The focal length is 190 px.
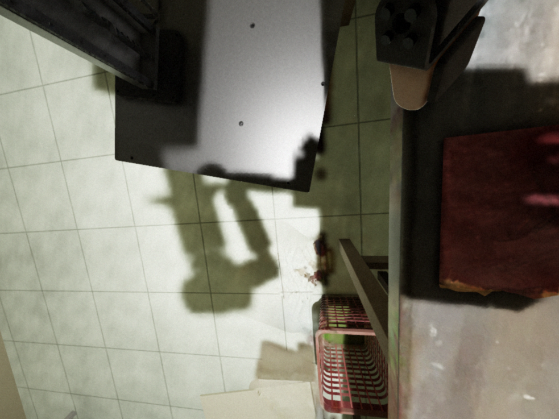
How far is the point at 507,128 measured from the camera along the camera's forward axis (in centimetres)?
10.9

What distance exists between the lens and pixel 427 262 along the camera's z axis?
0.416 ft

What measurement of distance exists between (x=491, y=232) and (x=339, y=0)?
0.584 meters

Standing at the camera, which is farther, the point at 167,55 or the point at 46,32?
the point at 167,55

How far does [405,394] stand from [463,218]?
5.28 inches

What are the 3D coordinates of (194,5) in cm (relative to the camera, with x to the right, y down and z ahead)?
(-21.7, -51.7, 47.8)

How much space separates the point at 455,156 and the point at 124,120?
2.458ft

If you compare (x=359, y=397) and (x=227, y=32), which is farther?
(x=359, y=397)

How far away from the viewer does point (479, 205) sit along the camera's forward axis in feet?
0.372

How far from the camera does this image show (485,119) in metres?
0.109

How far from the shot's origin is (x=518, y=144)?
104 millimetres

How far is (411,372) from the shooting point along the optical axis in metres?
0.141

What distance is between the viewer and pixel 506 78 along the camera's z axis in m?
0.105

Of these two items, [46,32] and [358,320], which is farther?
[358,320]

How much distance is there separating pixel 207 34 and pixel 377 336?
0.820 metres

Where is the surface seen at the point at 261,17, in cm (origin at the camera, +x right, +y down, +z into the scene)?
(-4.5, -46.8, 46.2)

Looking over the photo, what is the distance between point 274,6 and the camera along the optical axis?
0.455m
